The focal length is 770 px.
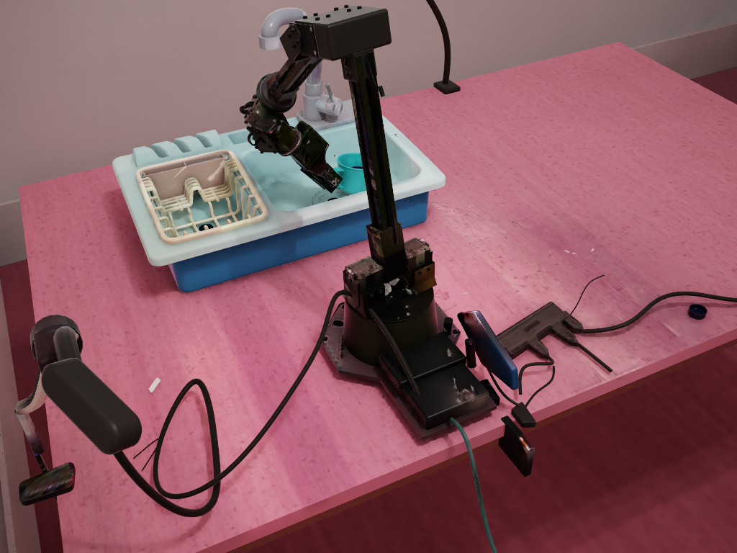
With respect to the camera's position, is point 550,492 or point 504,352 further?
point 550,492

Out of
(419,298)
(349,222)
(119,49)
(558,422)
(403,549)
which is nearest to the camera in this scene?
(419,298)

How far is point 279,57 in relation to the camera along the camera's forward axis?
236.1 cm

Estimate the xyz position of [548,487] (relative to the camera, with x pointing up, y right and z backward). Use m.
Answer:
(-0.449, 0.384, -1.637)

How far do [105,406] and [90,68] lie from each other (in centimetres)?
186.1

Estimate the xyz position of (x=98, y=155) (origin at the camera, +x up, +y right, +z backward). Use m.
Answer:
(0.358, -0.803, -2.283)

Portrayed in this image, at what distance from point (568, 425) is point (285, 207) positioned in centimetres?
96.8

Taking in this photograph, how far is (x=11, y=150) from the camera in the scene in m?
2.165

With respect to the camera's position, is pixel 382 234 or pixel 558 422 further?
pixel 558 422

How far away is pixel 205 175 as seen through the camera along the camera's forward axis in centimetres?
112.0

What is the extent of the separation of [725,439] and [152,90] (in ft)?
5.819

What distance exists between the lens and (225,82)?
2.329 meters

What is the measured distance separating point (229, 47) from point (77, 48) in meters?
0.426

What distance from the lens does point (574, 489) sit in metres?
1.629

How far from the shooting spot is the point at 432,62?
2.610 meters

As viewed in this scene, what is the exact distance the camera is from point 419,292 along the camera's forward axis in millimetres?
866

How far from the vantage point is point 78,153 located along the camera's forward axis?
225.4 centimetres
